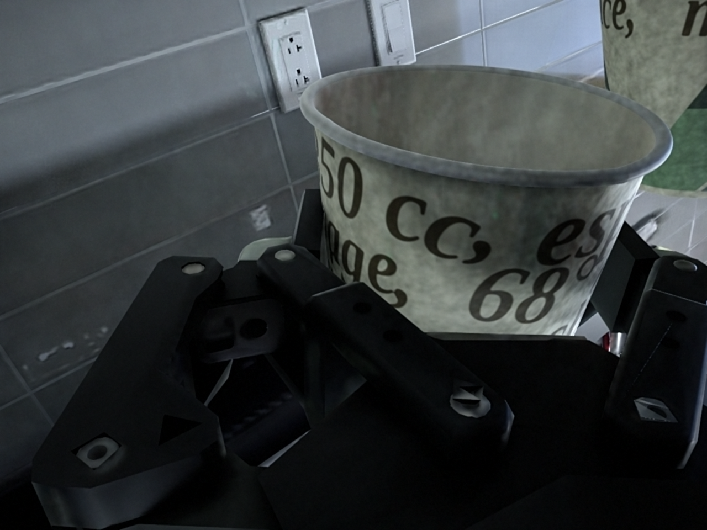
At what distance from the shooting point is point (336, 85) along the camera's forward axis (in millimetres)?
159

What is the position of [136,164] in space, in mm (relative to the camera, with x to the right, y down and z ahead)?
(-251, -117, 651)

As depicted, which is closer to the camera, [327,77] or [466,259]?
[466,259]

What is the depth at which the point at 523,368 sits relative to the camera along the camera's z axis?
96mm

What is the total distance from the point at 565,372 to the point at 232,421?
0.68 m

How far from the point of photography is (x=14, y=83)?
0.56m

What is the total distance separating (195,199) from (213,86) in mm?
139

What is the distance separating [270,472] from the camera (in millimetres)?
77

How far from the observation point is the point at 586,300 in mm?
134

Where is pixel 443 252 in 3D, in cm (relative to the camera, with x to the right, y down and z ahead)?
(1.9, -0.3, 11.6)

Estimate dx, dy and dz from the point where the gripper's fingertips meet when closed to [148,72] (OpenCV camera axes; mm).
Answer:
(-257, -198, 454)

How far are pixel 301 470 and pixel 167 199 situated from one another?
65.7 centimetres

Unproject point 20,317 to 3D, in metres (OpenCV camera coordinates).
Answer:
(-0.374, 0.059, 0.631)

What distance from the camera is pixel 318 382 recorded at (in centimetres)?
10.7

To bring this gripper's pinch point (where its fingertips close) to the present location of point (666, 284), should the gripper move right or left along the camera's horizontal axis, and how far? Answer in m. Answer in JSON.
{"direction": "right", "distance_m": 0.036}

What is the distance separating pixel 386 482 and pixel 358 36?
30.47 inches

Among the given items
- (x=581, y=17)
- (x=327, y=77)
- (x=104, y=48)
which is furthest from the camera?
(x=581, y=17)

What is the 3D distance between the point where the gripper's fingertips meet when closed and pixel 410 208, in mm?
62

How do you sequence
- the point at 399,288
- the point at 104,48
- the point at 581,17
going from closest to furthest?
the point at 399,288 → the point at 104,48 → the point at 581,17

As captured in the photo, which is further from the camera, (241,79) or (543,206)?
(241,79)

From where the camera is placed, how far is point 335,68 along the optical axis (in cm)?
76.5

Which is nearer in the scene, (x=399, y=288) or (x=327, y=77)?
(x=399, y=288)

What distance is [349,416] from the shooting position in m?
0.09

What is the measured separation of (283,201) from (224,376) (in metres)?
0.67

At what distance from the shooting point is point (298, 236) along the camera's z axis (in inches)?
5.27

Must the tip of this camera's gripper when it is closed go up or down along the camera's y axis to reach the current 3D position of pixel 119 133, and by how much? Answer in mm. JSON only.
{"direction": "up", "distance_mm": 131}

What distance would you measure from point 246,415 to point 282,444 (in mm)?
77
